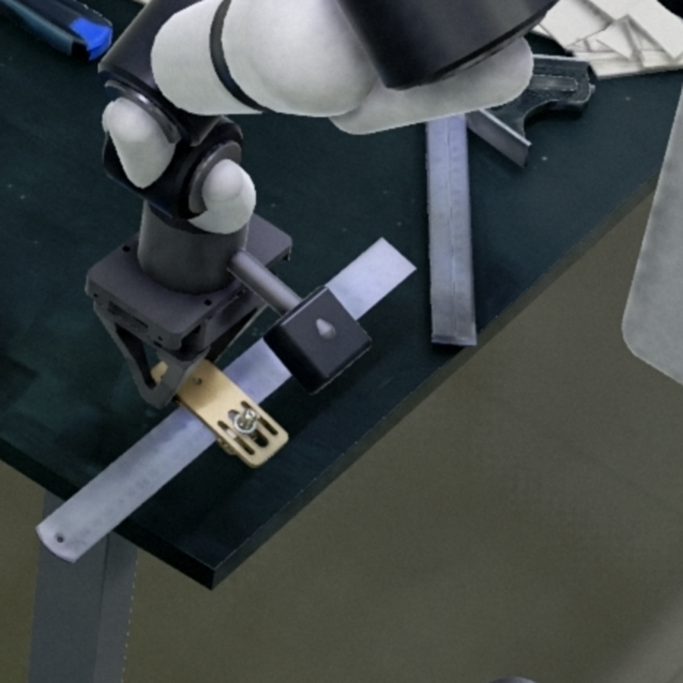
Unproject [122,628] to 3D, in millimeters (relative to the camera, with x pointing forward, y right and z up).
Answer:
(2097, -136, -177)

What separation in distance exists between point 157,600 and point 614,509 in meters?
0.439

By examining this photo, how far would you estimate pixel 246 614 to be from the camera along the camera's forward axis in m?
2.954

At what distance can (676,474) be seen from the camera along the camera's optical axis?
3133mm

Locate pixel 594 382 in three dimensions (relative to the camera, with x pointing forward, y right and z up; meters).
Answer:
(3.203, 0.239, -0.039)

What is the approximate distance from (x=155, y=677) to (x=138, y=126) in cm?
129.4

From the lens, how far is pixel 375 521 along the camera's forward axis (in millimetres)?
3048

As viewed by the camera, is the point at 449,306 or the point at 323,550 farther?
the point at 323,550

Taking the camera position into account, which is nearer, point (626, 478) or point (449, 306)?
point (449, 306)

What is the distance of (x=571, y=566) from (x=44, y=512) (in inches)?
42.59

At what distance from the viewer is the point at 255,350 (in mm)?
1902

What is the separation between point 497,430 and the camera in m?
3.144

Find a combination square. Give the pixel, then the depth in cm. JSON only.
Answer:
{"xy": [449, 149], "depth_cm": 214.6}

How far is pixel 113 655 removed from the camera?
210.9cm

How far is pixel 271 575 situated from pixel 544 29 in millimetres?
878

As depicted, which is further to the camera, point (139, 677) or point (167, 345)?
point (139, 677)

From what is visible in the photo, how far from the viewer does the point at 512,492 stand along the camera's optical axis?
3.093 metres

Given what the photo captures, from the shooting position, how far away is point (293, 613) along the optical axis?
2.962 meters
